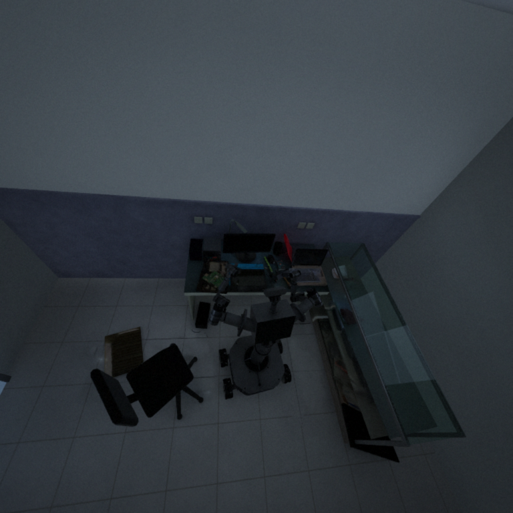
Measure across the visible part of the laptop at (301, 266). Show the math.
Actual size ~ 34.6 cm
Opposite edges: (291, 266), (321, 267)
Size in pixels = sqrt((321 - 291)**2 + (267 - 266)**2) = 30 px
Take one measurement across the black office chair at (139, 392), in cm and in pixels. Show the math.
Actual size ~ 74.1 cm
Opposite edges: (104, 405), (192, 375)
Size in pixels = sqrt((192 - 104)**2 + (405 - 375)**2) = 93 px
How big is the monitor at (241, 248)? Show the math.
Actual size ~ 50.6 cm
Opposite edges: (223, 248), (271, 248)
Size in pixels = 271 - 223 = 48 px
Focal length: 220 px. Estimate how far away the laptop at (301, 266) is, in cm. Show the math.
Distance from the camera = focal length * actual size / size in pixels = 220 * 34.6 / 30 = 253.7 cm
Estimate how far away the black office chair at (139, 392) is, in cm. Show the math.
Distance from the camera = focal length * actual size / size in pixels = 220 * 74.1 / 93 = 175.3 cm
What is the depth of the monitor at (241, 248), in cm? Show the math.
Distance from the camera = focal length * actual size / size in pixels = 220 * 50.6 / 48 = 231.9 cm
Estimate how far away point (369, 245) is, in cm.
286.5
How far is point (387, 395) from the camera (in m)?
1.711
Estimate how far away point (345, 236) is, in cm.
268.5
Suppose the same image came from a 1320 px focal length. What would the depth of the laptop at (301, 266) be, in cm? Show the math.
Distance from the camera = focal length * actual size / size in pixels = 1320 * 34.6 / 30 = 1522.4 cm
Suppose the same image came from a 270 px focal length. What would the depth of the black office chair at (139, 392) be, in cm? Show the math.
Distance from the camera = focal length * actual size / size in pixels = 270 * 74.1 / 93 = 215.1 cm
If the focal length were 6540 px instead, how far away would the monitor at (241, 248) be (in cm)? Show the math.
Distance from the camera = focal length * actual size / size in pixels = 6540 * 50.6 / 48 = 6894.2 cm
